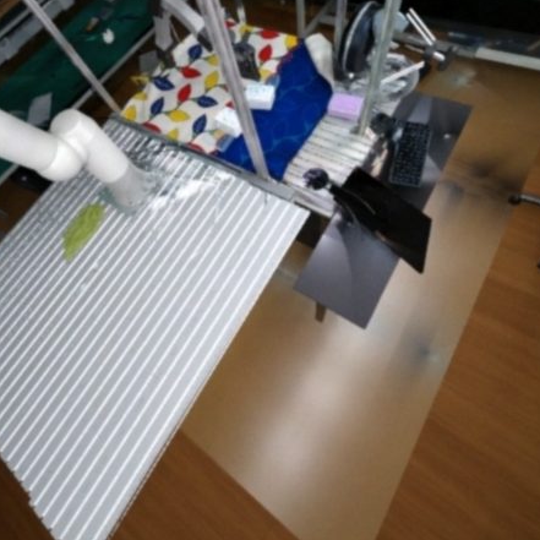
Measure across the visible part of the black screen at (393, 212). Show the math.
True size: about 17.2 cm
Endpoints: (375, 236), (405, 199)
Size in the image = sqrt((405 - 375)^2 + (236 - 199)^2) = 48 px
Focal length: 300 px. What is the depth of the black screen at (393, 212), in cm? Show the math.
Depth = focal length * true size / size in the image = 300 * 17.2 / 48 = 107.5 cm
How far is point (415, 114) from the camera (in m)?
1.208
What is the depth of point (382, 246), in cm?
102.9
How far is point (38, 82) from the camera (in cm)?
181.9
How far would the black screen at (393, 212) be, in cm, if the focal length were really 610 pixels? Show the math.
Depth = focal length * true size / size in the image = 610 * 17.2 / 48 = 218.6 cm
